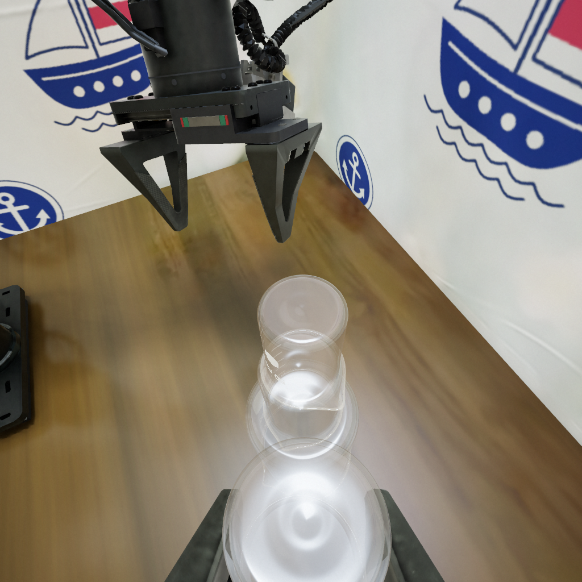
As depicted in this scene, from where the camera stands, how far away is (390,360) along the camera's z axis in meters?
0.42

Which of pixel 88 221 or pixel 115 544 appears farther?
pixel 88 221

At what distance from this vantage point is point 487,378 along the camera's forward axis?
15.78 inches

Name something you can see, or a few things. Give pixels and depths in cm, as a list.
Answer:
- small clear glass beaker (294, 335): 15.1 cm

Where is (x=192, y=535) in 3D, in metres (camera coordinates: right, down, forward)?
(-0.091, 0.225, 0.331)

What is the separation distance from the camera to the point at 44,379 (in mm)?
429

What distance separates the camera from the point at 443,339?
432 millimetres

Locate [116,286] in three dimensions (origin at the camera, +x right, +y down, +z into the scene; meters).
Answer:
(-0.246, -0.007, 0.507)

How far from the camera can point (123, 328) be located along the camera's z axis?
0.47 metres

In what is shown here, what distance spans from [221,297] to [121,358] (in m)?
0.14

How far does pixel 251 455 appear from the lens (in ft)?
1.21

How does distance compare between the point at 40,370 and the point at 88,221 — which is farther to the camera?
the point at 88,221

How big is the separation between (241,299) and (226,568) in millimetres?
416

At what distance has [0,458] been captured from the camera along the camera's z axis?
380 millimetres

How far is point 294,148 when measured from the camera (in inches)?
8.48

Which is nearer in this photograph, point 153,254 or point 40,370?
point 40,370

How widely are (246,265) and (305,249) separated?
0.292ft

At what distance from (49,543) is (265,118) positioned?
1.357 ft
